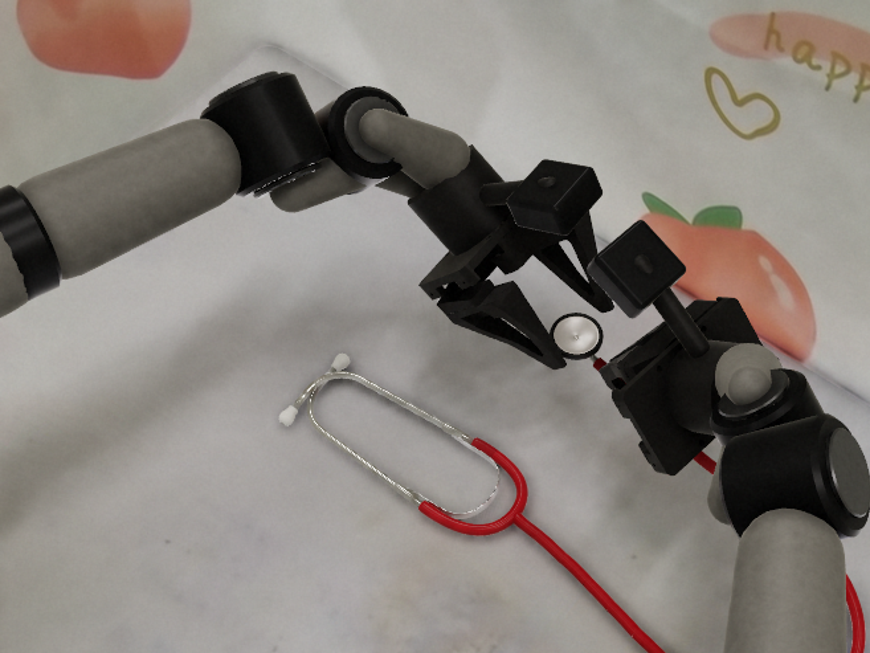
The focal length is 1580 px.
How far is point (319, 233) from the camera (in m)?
1.251
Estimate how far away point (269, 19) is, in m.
1.347
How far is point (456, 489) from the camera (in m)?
1.113
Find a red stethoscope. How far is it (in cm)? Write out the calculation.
Pixel: (343, 362)
Edges: (388, 484), (432, 414)
Size in pixels = sqrt((432 - 388)^2 + (484 - 414)^2) = 83 px
True size: about 6.2 cm
Depth = focal length * true size / size in pixels = 1580 * 6.2 / 83 = 118.0 cm
